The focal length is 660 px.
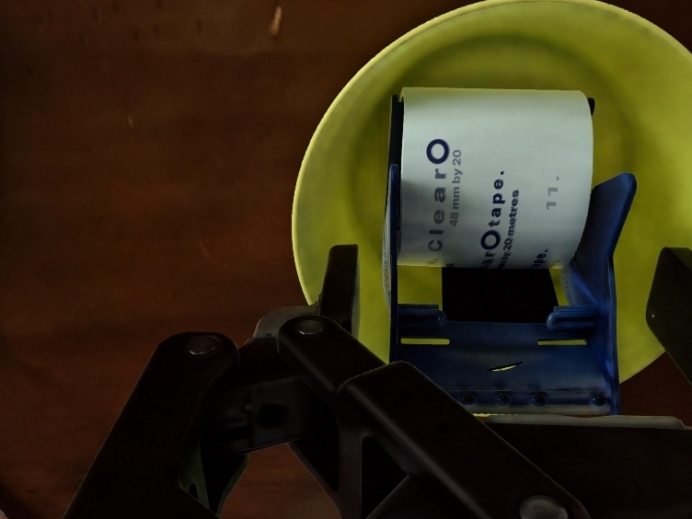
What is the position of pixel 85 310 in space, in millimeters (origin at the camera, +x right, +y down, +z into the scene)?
(-95, 19, 248)

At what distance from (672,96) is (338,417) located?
0.440ft

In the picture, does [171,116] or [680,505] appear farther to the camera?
[171,116]

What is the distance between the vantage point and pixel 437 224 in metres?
0.169

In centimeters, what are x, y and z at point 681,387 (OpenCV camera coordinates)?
(13.3, 5.1, 25.3)

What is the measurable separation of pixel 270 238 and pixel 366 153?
0.046m

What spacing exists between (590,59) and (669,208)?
51mm

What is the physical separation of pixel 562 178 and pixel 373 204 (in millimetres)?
72

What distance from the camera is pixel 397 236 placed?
0.207m

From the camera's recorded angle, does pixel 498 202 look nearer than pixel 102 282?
Yes

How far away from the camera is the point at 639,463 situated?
3.50 inches

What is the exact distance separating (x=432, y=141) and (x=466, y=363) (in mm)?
56

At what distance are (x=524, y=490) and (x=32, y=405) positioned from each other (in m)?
0.242

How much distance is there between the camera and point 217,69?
0.683ft

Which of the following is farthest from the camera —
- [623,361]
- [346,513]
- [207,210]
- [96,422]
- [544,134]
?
[96,422]

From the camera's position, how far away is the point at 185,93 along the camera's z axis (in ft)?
0.695

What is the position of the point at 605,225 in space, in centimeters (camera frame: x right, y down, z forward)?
(6.4, -0.8, 16.1)

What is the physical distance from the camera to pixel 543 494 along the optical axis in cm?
7.6

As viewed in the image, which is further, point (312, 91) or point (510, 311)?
point (312, 91)

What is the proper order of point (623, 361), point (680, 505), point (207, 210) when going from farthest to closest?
point (207, 210) > point (623, 361) > point (680, 505)

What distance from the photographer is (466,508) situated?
0.251 feet

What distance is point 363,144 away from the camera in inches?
8.36

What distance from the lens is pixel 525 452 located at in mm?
92
